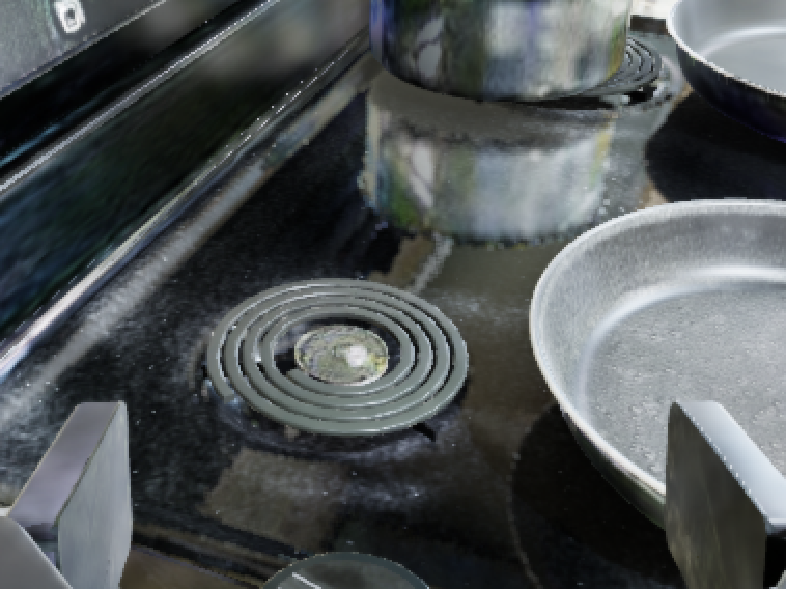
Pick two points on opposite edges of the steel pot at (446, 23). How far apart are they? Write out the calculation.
Real size ≈ 20.2 cm
Edges: (369, 15), (627, 34)
Apparent size = √((627 − 369)² + (34 − 15)²) = 259 px
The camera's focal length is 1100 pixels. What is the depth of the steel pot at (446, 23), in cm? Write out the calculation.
Depth = focal length × real size ÷ apparent size = 1100 × 20.2 ÷ 259 = 85.8 cm
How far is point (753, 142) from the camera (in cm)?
82.1
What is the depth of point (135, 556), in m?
0.465
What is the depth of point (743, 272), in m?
0.615
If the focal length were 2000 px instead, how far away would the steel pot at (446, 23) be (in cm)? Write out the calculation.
Depth = focal length × real size ÷ apparent size = 2000 × 20.2 ÷ 259 = 156.0 cm
